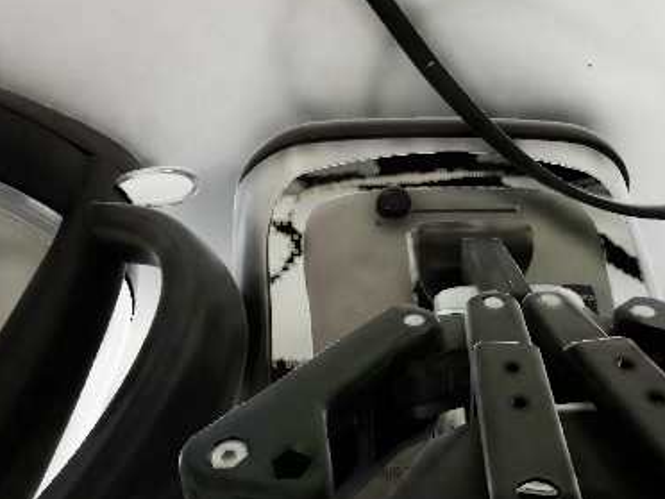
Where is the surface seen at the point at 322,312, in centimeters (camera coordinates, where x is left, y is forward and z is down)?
(0.3, 18.7, 2.0)

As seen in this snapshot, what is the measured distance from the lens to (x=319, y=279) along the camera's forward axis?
19.4 centimetres

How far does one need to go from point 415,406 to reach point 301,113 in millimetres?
157

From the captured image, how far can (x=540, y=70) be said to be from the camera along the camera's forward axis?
22.2cm

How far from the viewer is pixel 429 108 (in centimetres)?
23.9

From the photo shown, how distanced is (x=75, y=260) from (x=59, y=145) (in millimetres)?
54

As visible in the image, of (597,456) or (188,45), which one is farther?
(188,45)

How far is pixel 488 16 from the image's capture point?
0.205m

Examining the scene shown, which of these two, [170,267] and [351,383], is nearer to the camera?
[351,383]

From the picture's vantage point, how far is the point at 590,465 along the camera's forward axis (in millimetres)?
83

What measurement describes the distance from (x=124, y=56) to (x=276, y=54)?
0.059 metres

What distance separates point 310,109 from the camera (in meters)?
0.242

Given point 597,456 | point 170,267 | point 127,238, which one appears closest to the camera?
point 597,456

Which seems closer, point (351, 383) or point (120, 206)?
point (351, 383)

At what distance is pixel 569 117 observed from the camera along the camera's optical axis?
0.240 meters

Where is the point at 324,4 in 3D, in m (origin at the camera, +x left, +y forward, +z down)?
(0.003, 0.204, -0.090)

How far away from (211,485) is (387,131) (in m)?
0.161

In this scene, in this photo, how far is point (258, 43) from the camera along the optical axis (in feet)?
0.715

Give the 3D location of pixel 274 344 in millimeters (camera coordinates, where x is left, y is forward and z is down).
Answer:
(17, 181, 29)

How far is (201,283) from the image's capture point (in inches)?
6.72

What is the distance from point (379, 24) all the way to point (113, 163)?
0.405 ft

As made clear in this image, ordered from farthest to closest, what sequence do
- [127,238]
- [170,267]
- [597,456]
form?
[127,238] → [170,267] → [597,456]
